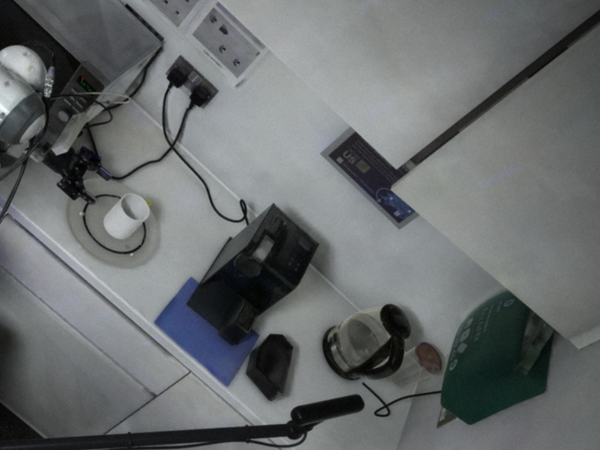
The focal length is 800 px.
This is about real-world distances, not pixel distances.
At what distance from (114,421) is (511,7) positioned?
5.142 ft

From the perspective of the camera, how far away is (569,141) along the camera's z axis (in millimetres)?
1584

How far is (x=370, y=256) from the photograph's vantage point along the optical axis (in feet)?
7.792

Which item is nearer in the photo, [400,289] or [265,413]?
[265,413]

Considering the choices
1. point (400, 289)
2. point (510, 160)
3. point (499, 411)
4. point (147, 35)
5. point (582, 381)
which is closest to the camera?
point (510, 160)

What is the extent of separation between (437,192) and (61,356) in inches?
45.66

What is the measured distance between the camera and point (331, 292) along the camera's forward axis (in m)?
2.472

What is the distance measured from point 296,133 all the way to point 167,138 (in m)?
0.385

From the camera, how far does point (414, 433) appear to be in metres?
2.280

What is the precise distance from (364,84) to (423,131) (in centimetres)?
16.6

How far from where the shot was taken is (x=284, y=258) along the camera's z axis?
2054mm

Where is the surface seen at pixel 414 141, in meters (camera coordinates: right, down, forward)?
(0.255, -0.186, 1.779)

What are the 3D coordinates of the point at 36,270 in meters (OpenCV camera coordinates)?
(-0.674, 0.116, 2.030)

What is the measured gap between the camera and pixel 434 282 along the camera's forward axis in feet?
7.700

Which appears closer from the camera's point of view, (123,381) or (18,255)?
(18,255)

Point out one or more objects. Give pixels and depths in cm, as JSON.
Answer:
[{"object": "black coffee machine", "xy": [255, 262], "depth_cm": 199.6}, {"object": "blue mat", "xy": [194, 339], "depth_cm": 204.7}, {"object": "black tray", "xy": [272, 362], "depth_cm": 212.6}, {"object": "glass jug", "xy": [380, 338], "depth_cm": 220.1}, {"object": "socket", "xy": [211, 91], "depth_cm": 223.4}, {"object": "white mug", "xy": [129, 208], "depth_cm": 207.0}]

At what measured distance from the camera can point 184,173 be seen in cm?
233.6

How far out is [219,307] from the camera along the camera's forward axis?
2.153m
